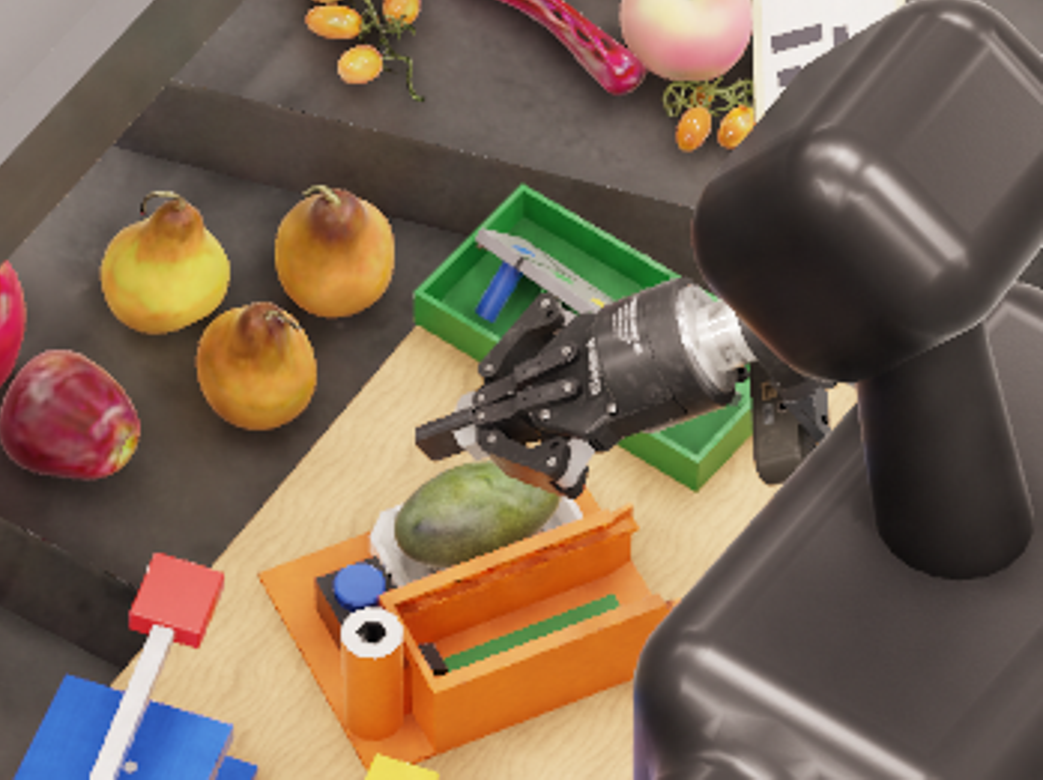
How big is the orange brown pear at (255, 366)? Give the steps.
Real size ≈ 7.7 cm
Endpoints: (228, 311), (285, 424)
Size in pixels = sqrt((285 - 228)^2 + (424 - 311)^2) = 127 px
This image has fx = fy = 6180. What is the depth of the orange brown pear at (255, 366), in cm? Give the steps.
Depth = focal length * real size / size in pixels = 6180 * 7.7 / 127 = 374.7 cm
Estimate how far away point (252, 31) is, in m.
4.017
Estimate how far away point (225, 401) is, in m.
3.775
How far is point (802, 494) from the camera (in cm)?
291.0
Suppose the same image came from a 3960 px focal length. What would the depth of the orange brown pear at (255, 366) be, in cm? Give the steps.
Depth = focal length * real size / size in pixels = 3960 * 7.7 / 127 = 240.1 cm
